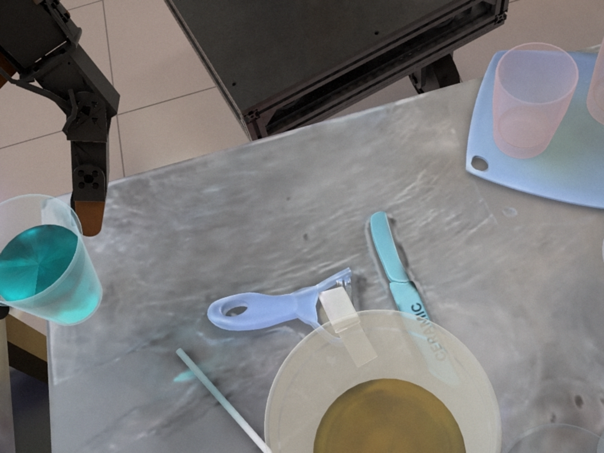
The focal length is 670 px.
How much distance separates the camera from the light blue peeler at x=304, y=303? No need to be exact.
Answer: 55 centimetres
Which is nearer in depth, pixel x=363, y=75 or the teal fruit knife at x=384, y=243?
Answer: the teal fruit knife at x=384, y=243
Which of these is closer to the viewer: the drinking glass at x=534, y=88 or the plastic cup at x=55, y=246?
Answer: the plastic cup
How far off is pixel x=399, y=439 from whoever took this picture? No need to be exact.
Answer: 49 centimetres
